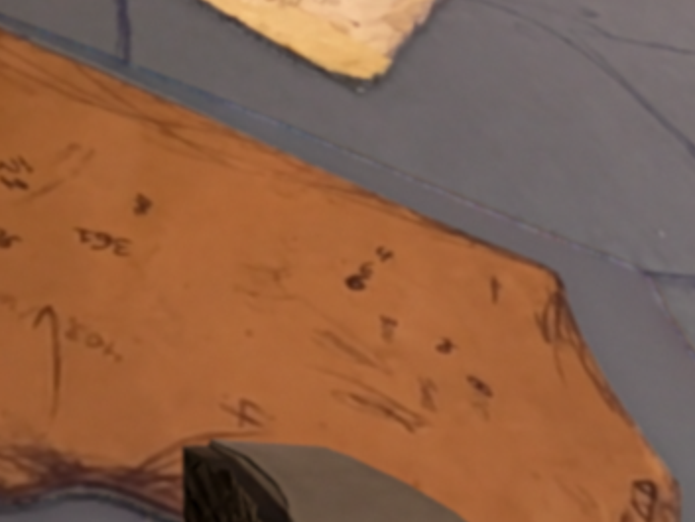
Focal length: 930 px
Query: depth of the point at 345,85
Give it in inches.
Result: It's 15.4 inches away.
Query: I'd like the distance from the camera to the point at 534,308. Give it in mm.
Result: It's roughly 317 millimeters from the lens.
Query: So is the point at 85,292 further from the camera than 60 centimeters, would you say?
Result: No.
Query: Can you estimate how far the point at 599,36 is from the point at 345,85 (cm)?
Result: Estimated: 20.8 centimeters.
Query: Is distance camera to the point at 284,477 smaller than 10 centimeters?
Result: Yes.
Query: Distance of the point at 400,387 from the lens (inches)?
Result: It's 10.5 inches away.
